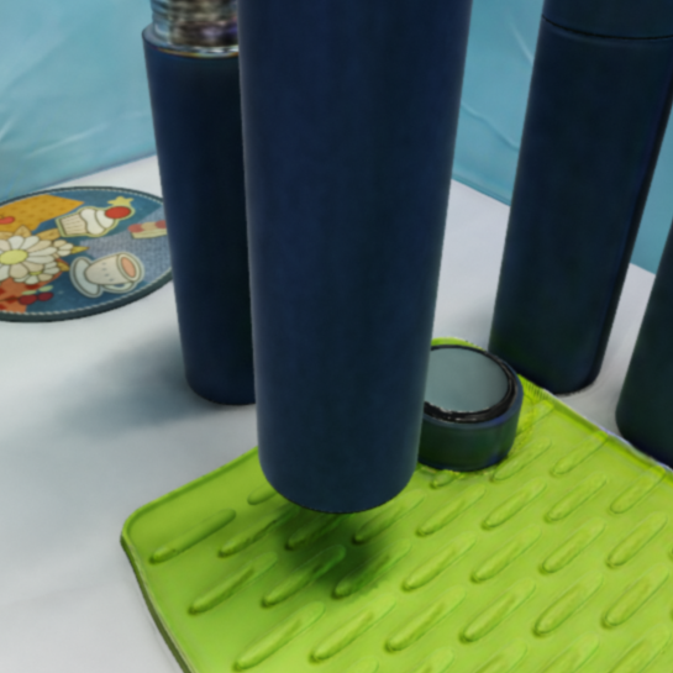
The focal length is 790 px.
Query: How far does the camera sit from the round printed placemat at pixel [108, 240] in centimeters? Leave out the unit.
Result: 55.6
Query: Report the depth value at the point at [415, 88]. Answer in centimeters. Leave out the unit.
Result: 19.9
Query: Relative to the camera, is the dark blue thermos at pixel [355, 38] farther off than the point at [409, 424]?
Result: nope
